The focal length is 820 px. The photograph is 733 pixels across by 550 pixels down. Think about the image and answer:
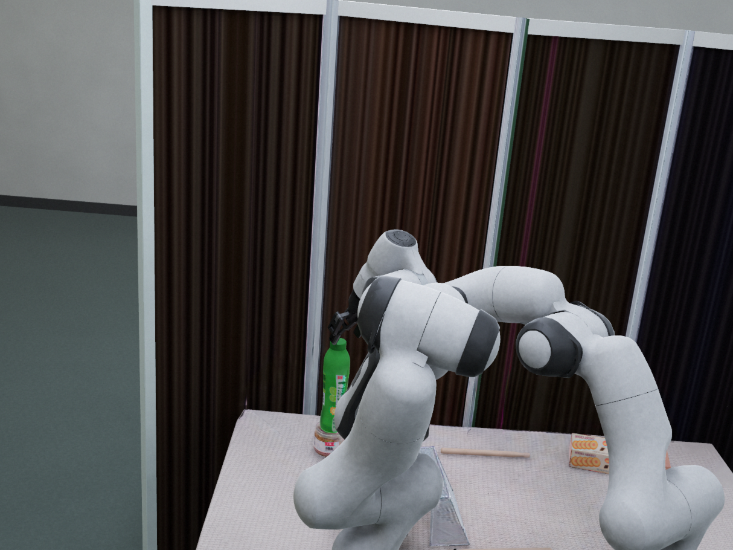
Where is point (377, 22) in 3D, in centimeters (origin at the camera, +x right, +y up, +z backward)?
(2.6, 61.6, -199.6)

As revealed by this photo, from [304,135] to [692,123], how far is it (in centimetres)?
99.1

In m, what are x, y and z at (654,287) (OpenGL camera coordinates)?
(0.791, -0.034, -2.249)

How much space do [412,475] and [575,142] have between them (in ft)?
3.519

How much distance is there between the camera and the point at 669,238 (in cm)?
219.6

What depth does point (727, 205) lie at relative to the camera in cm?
212.3

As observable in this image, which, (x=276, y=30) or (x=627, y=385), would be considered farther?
(x=276, y=30)

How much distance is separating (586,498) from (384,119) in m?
1.056

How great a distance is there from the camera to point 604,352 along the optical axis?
140.3cm

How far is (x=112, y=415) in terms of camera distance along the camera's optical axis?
11.250 ft

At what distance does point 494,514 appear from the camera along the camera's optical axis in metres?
1.902

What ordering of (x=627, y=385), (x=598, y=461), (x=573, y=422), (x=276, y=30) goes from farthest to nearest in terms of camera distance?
1. (x=573, y=422)
2. (x=598, y=461)
3. (x=276, y=30)
4. (x=627, y=385)

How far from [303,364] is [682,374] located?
106.7 cm

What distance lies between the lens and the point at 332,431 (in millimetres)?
2048

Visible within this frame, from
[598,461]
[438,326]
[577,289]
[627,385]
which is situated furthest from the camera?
[577,289]

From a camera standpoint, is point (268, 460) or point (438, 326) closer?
point (438, 326)

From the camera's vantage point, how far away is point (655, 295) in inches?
88.73

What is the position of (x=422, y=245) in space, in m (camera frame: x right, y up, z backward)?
(0.148, 0.079, -2.153)

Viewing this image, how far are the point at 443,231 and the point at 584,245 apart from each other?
384mm

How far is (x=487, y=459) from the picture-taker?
6.940 feet

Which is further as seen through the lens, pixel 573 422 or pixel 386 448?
pixel 573 422

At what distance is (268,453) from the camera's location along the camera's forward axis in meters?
2.061

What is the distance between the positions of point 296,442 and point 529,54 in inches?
44.29
